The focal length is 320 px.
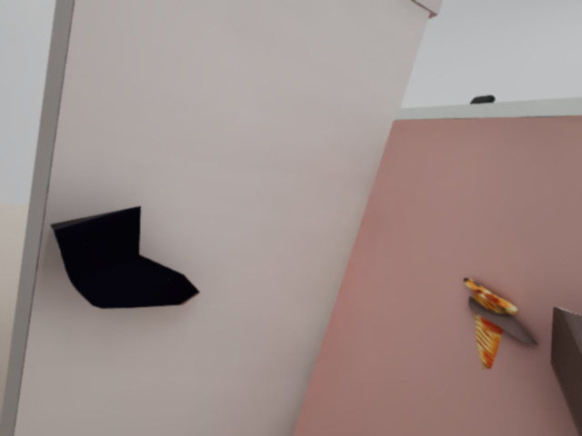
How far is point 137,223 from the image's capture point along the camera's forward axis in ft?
1.38

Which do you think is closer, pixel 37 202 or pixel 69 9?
pixel 69 9

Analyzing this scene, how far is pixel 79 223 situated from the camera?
1.248ft

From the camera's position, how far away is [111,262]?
0.41 meters

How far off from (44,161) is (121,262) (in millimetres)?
147

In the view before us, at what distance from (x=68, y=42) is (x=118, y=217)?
0.661 feet

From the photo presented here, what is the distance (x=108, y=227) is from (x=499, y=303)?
0.45m

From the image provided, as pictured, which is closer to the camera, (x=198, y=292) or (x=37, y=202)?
(x=37, y=202)

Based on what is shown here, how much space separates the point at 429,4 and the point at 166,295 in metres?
0.59

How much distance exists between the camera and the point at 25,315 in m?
0.40

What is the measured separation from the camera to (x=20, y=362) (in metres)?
0.41

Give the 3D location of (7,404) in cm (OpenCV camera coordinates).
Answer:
(-37.0, 24.4, 41.6)

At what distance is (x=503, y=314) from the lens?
1.027ft

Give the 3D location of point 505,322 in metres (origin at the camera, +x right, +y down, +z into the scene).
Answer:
(0.206, 0.100, 0.306)

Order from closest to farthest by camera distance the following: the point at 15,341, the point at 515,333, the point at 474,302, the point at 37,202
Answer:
1. the point at 515,333
2. the point at 474,302
3. the point at 37,202
4. the point at 15,341

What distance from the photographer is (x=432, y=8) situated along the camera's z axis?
1.617 ft

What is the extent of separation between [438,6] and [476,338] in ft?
1.59

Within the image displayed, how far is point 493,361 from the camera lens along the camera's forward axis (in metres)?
0.32

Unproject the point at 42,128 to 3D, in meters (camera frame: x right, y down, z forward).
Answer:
(-0.279, -0.100, 0.357)

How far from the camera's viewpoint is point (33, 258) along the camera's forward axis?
38.5 centimetres

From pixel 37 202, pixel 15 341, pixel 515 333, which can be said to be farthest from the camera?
pixel 15 341

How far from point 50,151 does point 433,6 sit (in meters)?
0.57

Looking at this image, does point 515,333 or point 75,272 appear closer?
point 515,333
